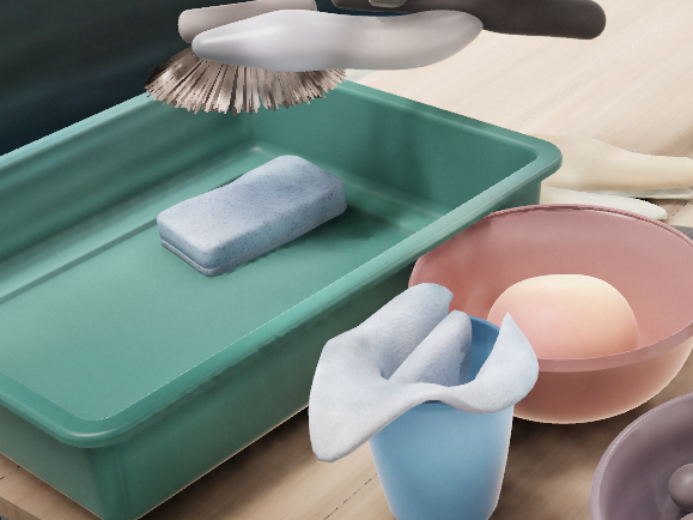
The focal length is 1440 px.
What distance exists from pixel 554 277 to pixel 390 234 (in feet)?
0.63

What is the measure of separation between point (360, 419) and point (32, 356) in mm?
275

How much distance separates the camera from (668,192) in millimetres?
879

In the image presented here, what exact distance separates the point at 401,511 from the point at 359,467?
53mm

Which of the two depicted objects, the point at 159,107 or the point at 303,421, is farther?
the point at 159,107

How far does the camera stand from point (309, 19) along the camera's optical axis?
2.606ft

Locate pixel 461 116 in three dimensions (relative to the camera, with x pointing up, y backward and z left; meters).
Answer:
(0.084, -0.846, -0.068)

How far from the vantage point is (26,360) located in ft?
2.56

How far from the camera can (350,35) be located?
79.7 cm

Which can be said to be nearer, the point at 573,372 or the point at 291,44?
the point at 573,372

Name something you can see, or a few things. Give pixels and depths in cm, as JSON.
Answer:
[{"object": "scrubbing brush", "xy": [293, 59], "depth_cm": 79.1}, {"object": "light blue block", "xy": [200, 241], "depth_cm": 83.8}]

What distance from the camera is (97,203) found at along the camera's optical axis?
0.90 metres

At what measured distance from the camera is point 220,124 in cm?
95.5

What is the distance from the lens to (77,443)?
60.7 cm

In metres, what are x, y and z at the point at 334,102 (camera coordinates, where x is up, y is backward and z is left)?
(0.099, -0.908, 0.008)

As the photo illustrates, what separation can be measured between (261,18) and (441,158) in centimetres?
14.2

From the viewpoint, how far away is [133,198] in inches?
36.12

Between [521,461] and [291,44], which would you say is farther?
[291,44]
